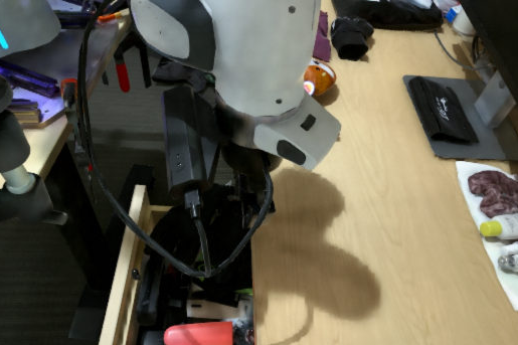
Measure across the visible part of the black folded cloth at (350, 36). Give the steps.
Actual size ≈ 9.2 cm
Opposite edges: (330, 33), (367, 40)
Apparent size = sqrt((367 - 330)^2 + (40 - 33)^2) = 38 px
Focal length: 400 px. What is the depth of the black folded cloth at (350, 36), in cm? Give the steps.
Distance from the camera = focal length * actual size / apparent size = 400 * 9.2 / 38 = 96.8 cm
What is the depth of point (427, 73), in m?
0.933
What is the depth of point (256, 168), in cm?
44.0
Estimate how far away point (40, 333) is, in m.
1.164
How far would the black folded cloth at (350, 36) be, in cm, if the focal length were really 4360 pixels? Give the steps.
Distance from the camera = focal length * actual size / apparent size = 4360 * 9.2 / 38 = 1055.6 cm
